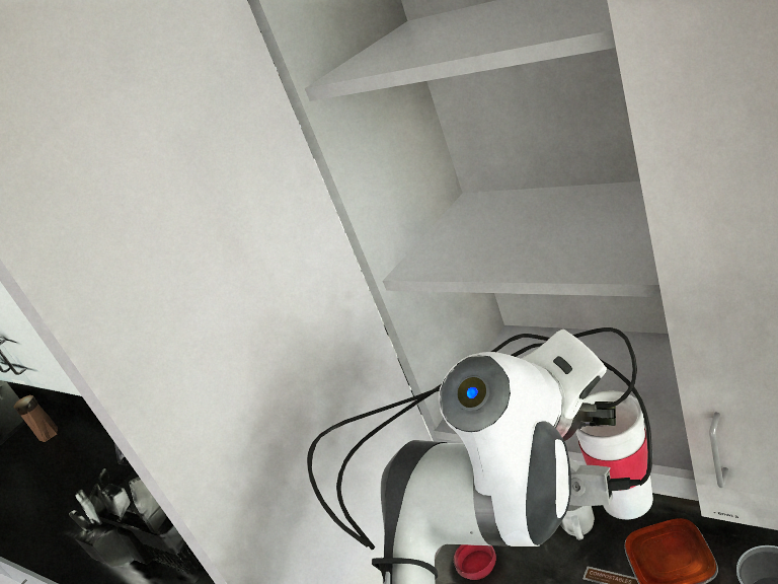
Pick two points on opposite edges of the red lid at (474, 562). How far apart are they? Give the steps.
Real size ≈ 9.7 cm
Edge pixels: (453, 562), (495, 562)
Size in the image = 495 - 453 = 42 px
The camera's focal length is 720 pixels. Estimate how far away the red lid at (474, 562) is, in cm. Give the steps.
Distance from the camera = focal length · real size / size in the image = 720 · 9.7 / 42 = 166.3 cm
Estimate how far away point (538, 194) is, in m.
1.202
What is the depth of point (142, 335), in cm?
70.4
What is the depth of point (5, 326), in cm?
189.5
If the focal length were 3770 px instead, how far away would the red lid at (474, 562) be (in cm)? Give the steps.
Distance from the camera = focal length · real size / size in the image = 3770 · 9.7 / 42 = 870.7 cm
